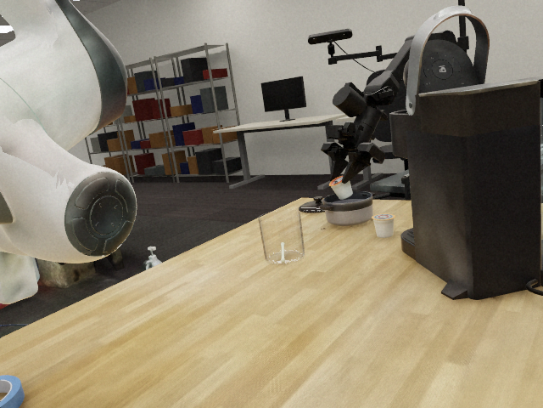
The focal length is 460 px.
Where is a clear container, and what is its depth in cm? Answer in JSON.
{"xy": [277, 223], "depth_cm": 91.0}
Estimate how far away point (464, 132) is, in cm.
62.4
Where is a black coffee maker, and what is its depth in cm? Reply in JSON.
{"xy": [485, 246], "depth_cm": 65.9}
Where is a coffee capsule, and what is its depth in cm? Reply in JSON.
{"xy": [342, 188], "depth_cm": 113.1}
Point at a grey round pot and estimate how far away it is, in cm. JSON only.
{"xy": [358, 205], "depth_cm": 110.4}
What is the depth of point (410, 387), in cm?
51.2
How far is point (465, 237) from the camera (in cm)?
66.5
